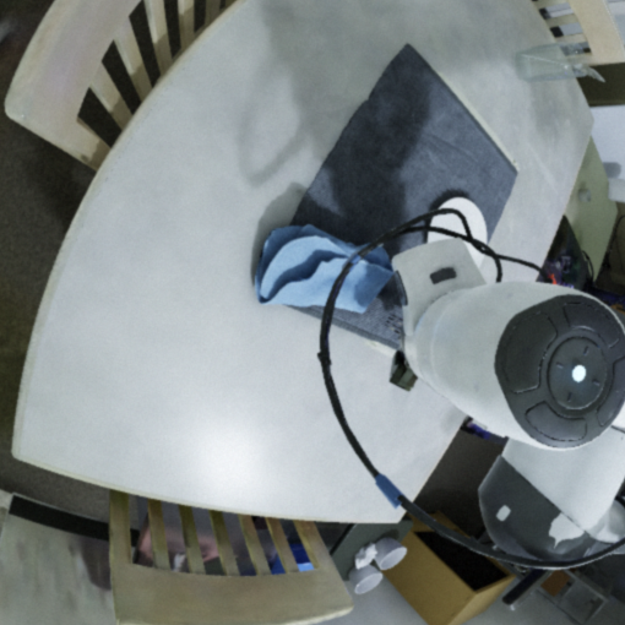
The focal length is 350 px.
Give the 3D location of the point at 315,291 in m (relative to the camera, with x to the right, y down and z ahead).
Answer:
(0.003, -0.025, 0.409)

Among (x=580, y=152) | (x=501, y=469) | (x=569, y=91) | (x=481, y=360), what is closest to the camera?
(x=481, y=360)

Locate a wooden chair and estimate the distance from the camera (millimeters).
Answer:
(48, 103), 192 millimeters

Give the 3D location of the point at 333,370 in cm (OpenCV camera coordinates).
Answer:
(3.0, 8.1, 48.4)

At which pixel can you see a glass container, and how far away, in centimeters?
(564, 66), 39.9 centimeters

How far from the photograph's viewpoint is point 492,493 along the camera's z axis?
18.9 centimetres

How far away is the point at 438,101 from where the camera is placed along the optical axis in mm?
440

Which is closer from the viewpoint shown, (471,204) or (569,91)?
(471,204)

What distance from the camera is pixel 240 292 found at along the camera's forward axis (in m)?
0.401

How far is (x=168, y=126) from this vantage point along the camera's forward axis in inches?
12.52

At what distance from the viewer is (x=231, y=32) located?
0.309 m

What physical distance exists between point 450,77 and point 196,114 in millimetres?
386

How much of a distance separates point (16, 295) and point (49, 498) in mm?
784

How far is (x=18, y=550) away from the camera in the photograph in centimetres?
68.7

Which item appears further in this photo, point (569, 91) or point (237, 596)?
point (569, 91)

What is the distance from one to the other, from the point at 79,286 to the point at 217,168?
7.57 inches

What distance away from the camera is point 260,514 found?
1.611 feet

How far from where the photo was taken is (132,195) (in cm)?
32.2

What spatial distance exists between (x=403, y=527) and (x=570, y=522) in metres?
1.333
